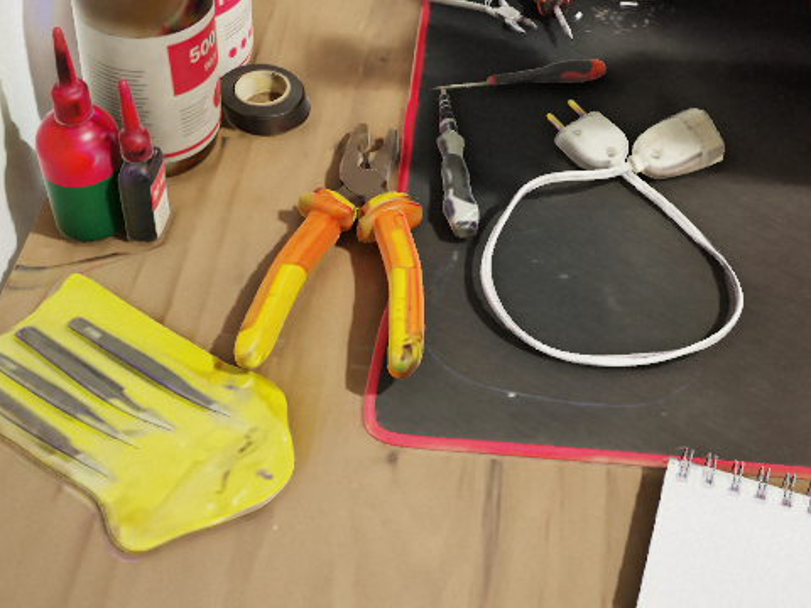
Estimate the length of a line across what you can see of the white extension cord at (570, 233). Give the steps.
True span: about 13.3 cm
Edges: (492, 233), (702, 233)
Apparent span = 702 - 492 = 210 px
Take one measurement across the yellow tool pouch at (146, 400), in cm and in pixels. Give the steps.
True span: about 9.8 cm
Edges: (77, 484), (193, 344)
Apparent span = sqrt((193 - 77)^2 + (484 - 344)^2) = 182 px
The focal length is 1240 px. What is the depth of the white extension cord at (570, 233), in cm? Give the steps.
Distance from the camera = focal length * true span / apparent span = 1240 * 13.3 / 210 = 78.5 cm
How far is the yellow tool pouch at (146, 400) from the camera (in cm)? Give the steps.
Distance from the camera = focal length * true span / apparent span = 1240 * 9.8 / 182 = 66.8 cm
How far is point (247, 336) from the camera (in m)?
0.65
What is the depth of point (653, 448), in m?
0.64
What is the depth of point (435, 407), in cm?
65.3
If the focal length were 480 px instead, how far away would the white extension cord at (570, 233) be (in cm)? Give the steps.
Distance from the camera = focal length * true span / apparent span = 480 * 13.3 / 210 = 30.4 cm
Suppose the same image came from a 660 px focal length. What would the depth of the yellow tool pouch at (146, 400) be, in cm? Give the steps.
Distance from the camera = focal length * true span / apparent span = 660 * 9.8 / 182 = 35.5 cm
